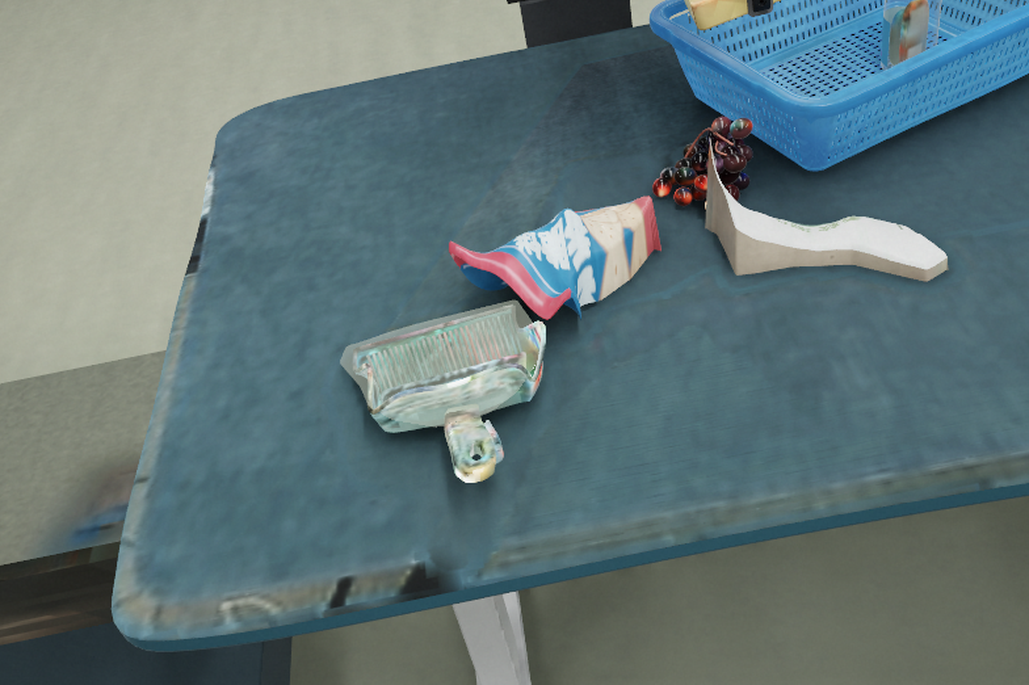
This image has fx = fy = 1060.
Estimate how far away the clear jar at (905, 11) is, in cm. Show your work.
True size ≈ 5.2 cm
Edge pixels: (883, 10), (939, 15)
Apparent size = sqrt((939 - 883)^2 + (15 - 10)^2) = 56 px
Distance = focal length * true size / apparent size = 1060 * 5.2 / 56 = 98.4 cm
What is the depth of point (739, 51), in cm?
112.3
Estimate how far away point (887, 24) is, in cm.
104.7
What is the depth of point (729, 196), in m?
0.899
